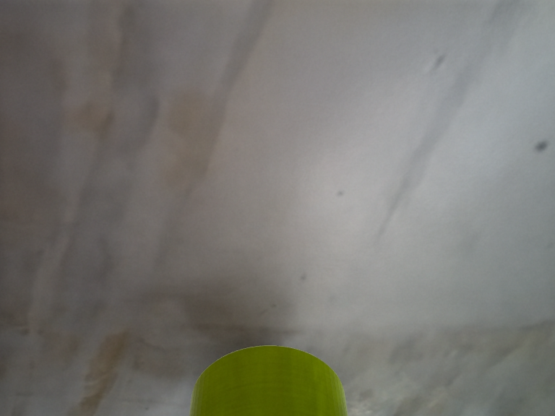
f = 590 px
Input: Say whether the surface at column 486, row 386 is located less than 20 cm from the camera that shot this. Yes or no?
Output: yes
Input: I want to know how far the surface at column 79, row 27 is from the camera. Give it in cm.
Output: 9.3 cm
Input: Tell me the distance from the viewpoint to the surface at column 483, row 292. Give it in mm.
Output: 120 mm
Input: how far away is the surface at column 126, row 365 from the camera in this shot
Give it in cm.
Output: 13.0 cm
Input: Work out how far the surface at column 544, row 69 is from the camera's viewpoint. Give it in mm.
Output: 97 mm
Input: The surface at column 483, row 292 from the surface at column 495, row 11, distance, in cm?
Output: 5.6 cm
